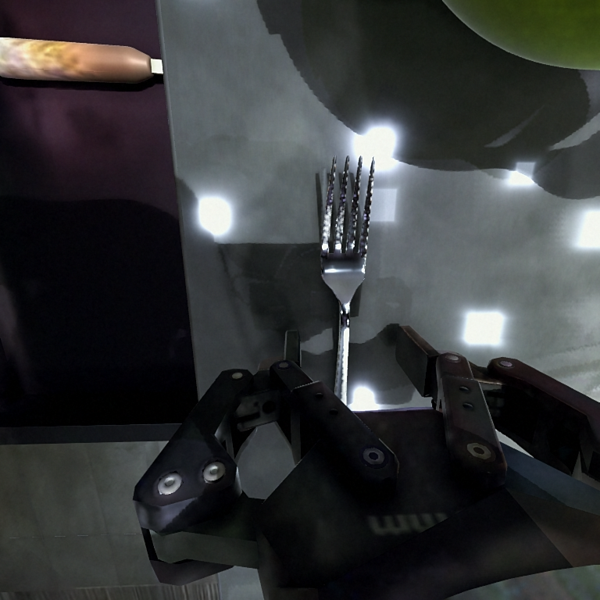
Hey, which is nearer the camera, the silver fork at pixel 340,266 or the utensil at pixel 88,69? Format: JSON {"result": "silver fork"}
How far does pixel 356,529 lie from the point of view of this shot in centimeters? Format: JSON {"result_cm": 6.2}
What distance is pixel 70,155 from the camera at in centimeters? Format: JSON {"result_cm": 25.2}
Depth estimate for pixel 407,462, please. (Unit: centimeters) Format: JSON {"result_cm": 7.8}
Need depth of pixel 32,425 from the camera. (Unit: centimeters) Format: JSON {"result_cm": 26.8}
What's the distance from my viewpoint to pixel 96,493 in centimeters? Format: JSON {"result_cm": 134.5}
